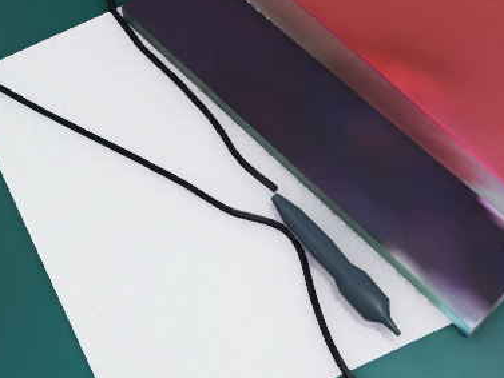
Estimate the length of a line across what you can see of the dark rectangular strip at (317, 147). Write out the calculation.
Actual size ≈ 6.5 cm
Endpoints: (292, 175), (362, 99)
Size in pixels = √((362 - 292)² + (175 - 99)²) = 103 px
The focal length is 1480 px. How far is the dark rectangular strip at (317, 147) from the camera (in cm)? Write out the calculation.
Distance = focal length × actual size / size in pixels = 1480 × 6.5 / 103 = 93.4 cm
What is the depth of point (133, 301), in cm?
89.8
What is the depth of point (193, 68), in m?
0.943
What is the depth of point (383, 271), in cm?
88.5
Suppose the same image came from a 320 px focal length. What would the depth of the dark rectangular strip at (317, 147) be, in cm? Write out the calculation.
Distance = focal length × actual size / size in pixels = 320 × 6.5 / 103 = 20.2 cm
